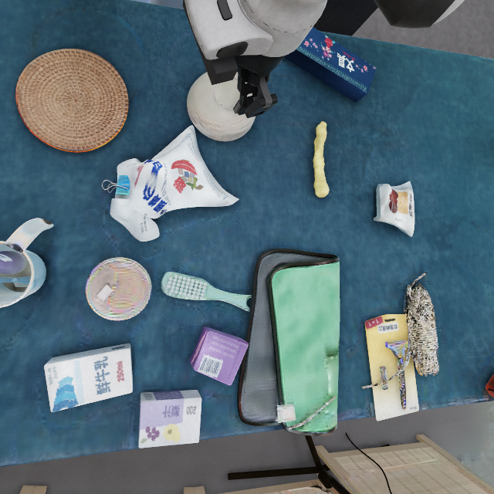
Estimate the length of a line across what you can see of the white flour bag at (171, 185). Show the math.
Real span ≈ 16.0 cm
Opposite edges: (112, 217), (206, 167)
Span in pixels = √((206 − 112)² + (217 − 167)²) = 106 px
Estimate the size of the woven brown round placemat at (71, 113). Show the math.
Real span ≈ 15.7 cm
Opposite edges: (71, 48), (71, 152)
Span in pixels = 152 − 48 = 104 px
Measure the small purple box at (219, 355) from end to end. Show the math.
Real span ≈ 7.5 cm
Opposite edges: (196, 345), (240, 364)
Span in pixels = √((240 − 196)² + (364 − 345)²) = 48 px
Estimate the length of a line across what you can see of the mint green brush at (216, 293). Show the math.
Real span ≈ 14.1 cm
Opposite edges: (161, 282), (247, 299)
Span in pixels = √((247 − 161)² + (299 − 282)²) = 88 px
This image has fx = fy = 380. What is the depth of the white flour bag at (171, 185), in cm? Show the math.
Distance = focal length × real span / span in pixels = 380 × 16.0 / 106 = 57.4 cm
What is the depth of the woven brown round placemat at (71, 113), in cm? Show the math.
Distance = focal length × real span / span in pixels = 380 × 15.7 / 104 = 57.4 cm
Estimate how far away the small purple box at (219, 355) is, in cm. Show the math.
Distance = focal length × real span / span in pixels = 380 × 7.5 / 48 = 59.4 cm
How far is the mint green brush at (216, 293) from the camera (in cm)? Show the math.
Distance = focal length × real span / span in pixels = 380 × 14.1 / 88 = 60.9 cm
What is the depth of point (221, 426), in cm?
61.0
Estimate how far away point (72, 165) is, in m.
0.57
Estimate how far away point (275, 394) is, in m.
0.63
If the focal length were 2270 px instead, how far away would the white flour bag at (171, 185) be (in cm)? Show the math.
Distance = focal length × real span / span in pixels = 2270 × 16.0 / 106 = 342.6 cm
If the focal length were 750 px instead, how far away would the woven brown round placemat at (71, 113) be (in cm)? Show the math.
Distance = focal length × real span / span in pixels = 750 × 15.7 / 104 = 113.2 cm
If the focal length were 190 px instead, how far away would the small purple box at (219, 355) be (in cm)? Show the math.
Distance = focal length × real span / span in pixels = 190 × 7.5 / 48 = 29.7 cm
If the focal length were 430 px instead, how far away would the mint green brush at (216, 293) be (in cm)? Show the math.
Distance = focal length × real span / span in pixels = 430 × 14.1 / 88 = 68.9 cm
